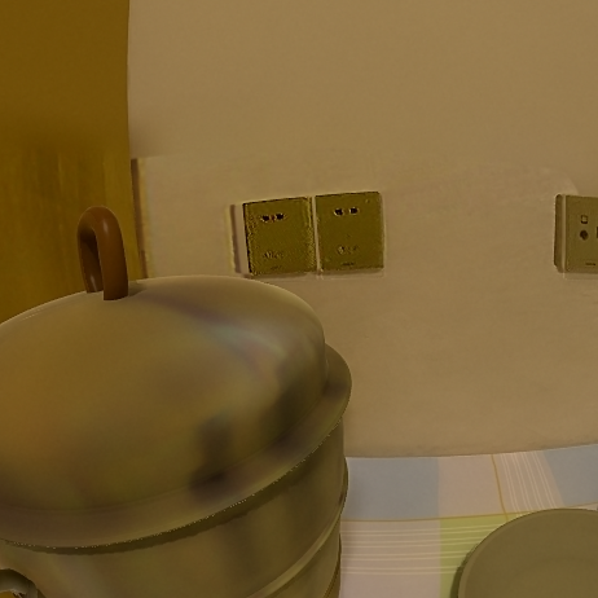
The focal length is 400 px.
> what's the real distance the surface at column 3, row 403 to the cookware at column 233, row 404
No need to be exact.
4 inches
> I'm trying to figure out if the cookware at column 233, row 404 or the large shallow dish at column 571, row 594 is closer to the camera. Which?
The cookware
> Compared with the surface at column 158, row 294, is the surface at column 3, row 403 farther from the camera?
No
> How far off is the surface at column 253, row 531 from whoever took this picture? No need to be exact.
6 inches
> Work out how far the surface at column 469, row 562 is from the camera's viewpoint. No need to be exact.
10 inches
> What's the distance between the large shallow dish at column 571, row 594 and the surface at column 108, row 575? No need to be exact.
14 inches
